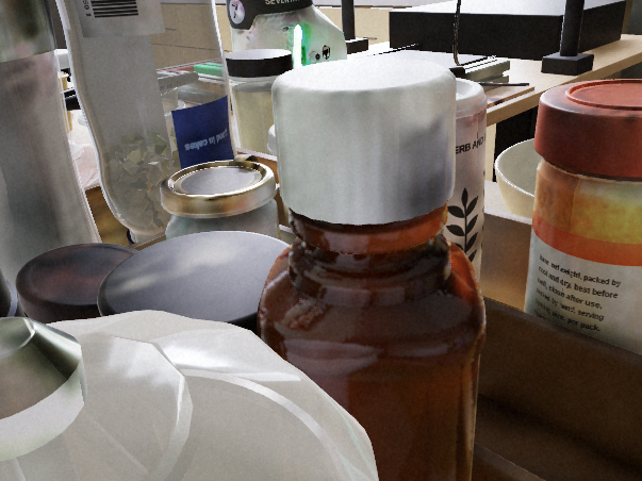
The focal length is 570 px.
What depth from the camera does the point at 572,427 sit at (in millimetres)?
201

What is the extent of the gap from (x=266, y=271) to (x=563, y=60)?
1039mm

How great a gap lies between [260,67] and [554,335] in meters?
0.289

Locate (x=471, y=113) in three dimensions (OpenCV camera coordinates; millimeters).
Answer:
(56, -47, 209)

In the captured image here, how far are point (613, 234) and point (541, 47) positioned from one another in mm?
1115

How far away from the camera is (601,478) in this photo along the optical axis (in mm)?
186

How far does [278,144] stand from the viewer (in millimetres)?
89

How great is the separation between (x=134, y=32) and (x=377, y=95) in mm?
226

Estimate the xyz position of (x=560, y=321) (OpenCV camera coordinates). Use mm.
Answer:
(83, 28, 195)

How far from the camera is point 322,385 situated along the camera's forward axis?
92mm

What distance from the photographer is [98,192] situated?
343 mm

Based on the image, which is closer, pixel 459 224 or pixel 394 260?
pixel 394 260

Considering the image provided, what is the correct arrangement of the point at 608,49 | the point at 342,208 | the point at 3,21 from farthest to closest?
the point at 608,49 > the point at 3,21 > the point at 342,208

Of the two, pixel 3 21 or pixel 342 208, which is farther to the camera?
pixel 3 21

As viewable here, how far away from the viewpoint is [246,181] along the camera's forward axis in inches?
9.60

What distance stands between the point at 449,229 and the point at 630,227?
7.3 centimetres

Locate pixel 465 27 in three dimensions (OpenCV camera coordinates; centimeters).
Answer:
(32.3, -47.6, 125.6)

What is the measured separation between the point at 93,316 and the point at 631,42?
57.83 inches

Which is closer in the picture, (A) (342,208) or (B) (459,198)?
(A) (342,208)

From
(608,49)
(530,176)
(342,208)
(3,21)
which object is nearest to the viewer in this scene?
(342,208)

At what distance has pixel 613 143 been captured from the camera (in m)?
0.158

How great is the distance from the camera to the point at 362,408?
0.093 m

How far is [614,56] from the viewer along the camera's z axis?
3.801 ft
